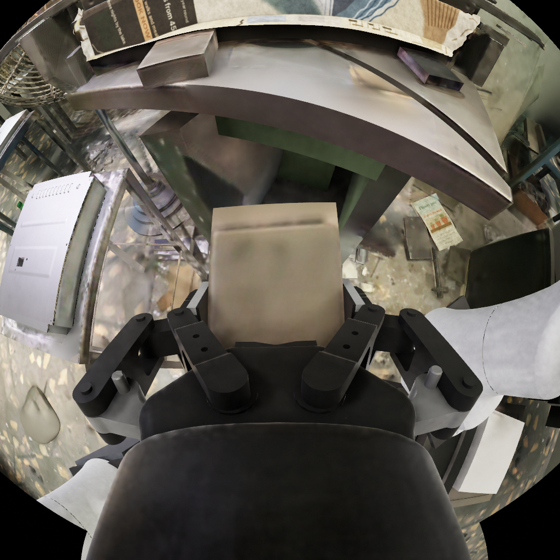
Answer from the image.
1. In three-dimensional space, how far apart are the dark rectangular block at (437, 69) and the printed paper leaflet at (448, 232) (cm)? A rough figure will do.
110 centimetres
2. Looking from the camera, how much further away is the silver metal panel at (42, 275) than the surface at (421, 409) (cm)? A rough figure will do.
23 centimetres
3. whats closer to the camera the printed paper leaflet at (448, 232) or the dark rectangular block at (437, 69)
the dark rectangular block
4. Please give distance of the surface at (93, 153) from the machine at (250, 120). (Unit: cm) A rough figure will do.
169 centimetres
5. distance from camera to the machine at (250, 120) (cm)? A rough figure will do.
22 centimetres
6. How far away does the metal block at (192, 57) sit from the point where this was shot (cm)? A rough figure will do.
16 centimetres
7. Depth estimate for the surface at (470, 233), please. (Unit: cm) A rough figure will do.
109 centimetres
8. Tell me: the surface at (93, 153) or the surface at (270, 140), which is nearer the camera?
the surface at (270, 140)
